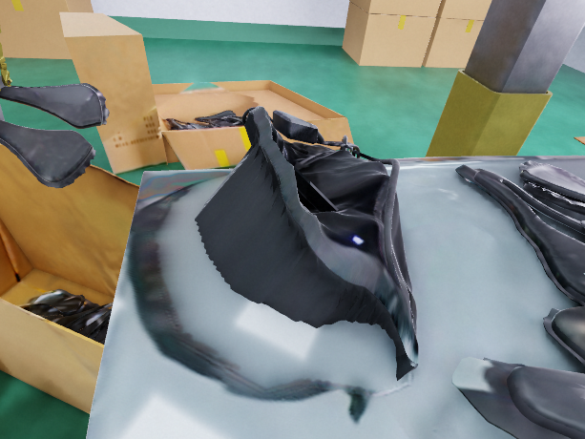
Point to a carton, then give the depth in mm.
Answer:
(138, 138), 1630 mm

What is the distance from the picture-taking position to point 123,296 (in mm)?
281

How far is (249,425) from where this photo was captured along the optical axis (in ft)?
0.713

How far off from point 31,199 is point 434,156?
110.4cm

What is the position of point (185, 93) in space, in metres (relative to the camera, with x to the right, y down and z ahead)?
(-0.694, -0.822, 2.200)

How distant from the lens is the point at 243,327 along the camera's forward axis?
0.879 ft

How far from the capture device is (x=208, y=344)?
256mm

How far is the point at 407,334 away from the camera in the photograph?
0.239 metres

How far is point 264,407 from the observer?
0.226 m

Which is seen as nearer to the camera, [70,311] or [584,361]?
[584,361]

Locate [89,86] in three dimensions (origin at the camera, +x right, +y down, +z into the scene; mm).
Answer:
(-294, -193, 493)

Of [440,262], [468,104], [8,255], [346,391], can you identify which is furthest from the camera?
[8,255]

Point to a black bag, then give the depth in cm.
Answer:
(267,215), 29.1 cm

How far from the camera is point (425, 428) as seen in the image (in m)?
0.223

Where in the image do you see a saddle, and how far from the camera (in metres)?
[572, 184], 0.447 metres

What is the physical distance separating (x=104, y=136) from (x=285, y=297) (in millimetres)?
1599

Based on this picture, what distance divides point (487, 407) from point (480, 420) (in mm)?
94

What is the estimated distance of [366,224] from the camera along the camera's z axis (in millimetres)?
265

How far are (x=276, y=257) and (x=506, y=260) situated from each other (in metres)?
0.243

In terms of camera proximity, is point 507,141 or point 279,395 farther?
point 507,141
